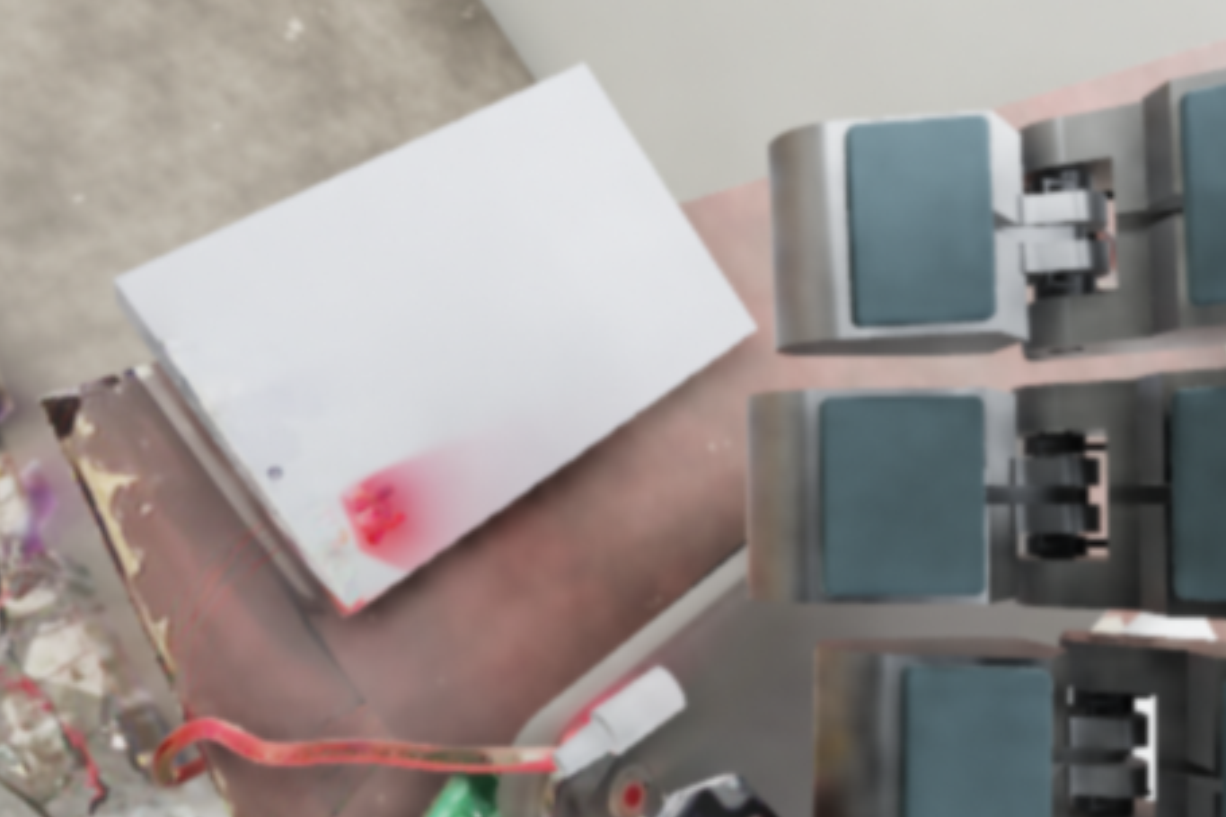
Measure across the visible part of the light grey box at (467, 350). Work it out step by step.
Actual size: about 8.3 cm
Edge pixels: (342, 172), (552, 471)
Size in pixels = sqrt((552 - 342)^2 + (471 - 172)^2) = 365 px
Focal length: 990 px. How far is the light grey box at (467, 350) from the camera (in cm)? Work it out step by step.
Depth = focal length * actual size / size in pixels = 990 * 8.3 / 365 = 22.5 cm
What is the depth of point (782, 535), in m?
0.113
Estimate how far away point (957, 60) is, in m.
0.762
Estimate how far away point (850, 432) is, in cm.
10.9
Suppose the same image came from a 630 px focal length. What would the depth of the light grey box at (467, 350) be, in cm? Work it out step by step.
Depth = focal length * actual size / size in pixels = 630 * 8.3 / 365 = 14.3 cm
